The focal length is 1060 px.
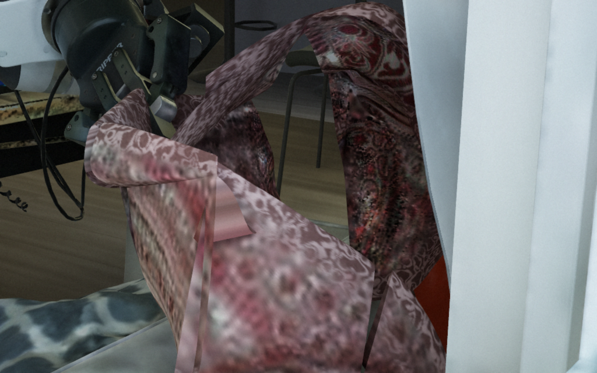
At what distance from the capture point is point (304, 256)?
0.617 metres

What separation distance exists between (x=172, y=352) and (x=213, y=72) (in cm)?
20.3

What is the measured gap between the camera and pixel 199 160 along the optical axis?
59.6cm

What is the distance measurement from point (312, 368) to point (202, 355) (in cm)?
7.0

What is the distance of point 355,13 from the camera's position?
77.2cm

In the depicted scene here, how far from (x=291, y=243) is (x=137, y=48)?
27.4cm

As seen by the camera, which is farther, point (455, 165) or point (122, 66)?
point (122, 66)

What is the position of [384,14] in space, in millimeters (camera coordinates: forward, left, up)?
(772, -63, 126)

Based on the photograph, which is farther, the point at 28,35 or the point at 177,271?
the point at 28,35

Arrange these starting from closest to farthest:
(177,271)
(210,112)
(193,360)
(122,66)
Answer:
1. (193,360)
2. (177,271)
3. (210,112)
4. (122,66)

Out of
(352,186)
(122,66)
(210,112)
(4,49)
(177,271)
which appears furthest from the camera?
(352,186)

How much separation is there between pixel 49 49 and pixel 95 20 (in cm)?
8.7

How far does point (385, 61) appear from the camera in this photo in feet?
2.803

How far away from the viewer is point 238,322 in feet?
1.942

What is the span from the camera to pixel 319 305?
619 mm

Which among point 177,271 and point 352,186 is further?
point 352,186

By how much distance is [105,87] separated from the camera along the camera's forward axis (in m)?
0.817

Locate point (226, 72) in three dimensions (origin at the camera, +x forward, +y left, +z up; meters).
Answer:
(0.757, 0.052, 0.082)

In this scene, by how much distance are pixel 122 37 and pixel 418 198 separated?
0.292 m

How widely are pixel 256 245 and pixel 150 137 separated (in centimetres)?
9.7

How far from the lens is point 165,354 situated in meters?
0.759

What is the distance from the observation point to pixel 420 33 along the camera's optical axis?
0.608 meters

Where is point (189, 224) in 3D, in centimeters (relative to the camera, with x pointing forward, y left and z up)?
(60.7, 6.2, -2.2)
